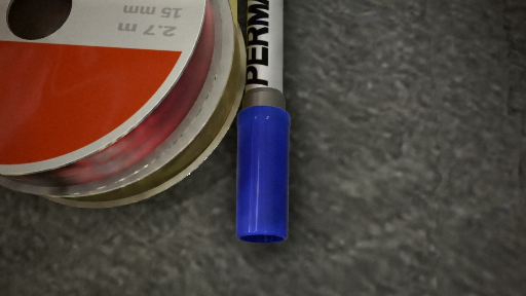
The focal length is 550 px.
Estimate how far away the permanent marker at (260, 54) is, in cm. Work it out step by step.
Physical span ~ 1.2 cm
Edge pixels: (246, 54), (282, 54)
Span in the image = 282 - 246 = 36 px
Depth = focal length * physical span / span in the image = 550 * 1.2 / 36 = 18.3 cm
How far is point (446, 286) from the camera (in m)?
0.163
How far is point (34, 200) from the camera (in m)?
0.189
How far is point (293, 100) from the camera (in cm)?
18.8
